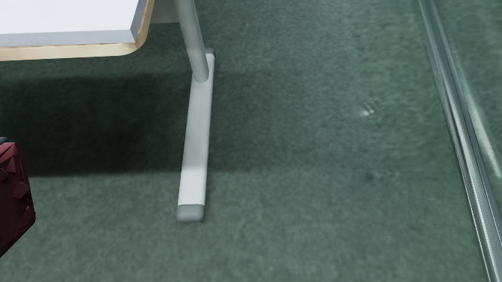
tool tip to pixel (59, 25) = 15.9 in
